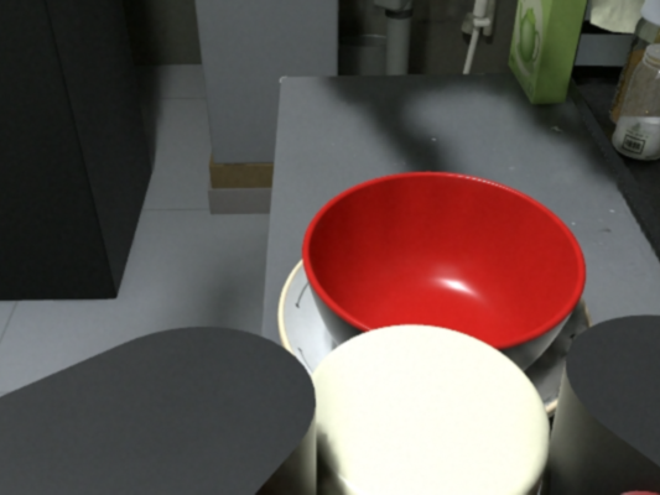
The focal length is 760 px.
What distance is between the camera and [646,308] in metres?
0.534

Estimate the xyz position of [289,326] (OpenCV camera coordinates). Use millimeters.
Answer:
(-26, 49, 475)

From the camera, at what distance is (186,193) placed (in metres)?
2.028

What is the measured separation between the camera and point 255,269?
1788 mm

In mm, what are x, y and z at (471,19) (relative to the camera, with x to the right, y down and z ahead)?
(361, -584, 1951)

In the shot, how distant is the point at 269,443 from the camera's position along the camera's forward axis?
0.226 feet

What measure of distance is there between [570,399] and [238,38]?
1672mm

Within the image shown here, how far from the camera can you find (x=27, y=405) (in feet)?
0.240

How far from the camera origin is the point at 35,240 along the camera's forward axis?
1588mm

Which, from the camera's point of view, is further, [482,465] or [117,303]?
[117,303]

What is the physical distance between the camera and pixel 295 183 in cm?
65.3

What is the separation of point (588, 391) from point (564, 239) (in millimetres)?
401

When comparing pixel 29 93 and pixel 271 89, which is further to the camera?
pixel 271 89

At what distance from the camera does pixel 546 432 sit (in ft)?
0.281

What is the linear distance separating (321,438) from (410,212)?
1.444ft

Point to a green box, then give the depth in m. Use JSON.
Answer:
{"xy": [546, 72], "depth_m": 0.738}

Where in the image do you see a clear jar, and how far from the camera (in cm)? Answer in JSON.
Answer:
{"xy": [656, 98], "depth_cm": 61.4}

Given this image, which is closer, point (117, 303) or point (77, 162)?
point (77, 162)

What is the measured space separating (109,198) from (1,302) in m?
0.351
